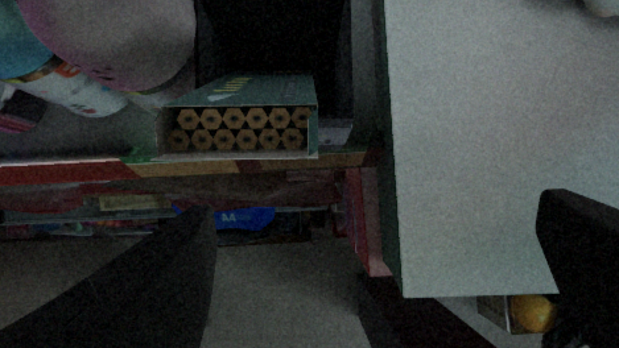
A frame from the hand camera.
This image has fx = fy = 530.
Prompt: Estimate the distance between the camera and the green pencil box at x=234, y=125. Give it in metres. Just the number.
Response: 0.166

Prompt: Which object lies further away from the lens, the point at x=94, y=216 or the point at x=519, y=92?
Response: point at x=94, y=216

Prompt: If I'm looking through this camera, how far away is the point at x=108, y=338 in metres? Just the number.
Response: 0.064

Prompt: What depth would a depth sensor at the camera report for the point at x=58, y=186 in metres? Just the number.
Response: 0.608

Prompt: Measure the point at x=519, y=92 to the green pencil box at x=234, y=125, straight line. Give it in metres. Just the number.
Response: 0.188

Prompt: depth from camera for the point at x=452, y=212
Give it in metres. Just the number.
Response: 0.290

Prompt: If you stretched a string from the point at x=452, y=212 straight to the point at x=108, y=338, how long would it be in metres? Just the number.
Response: 0.248

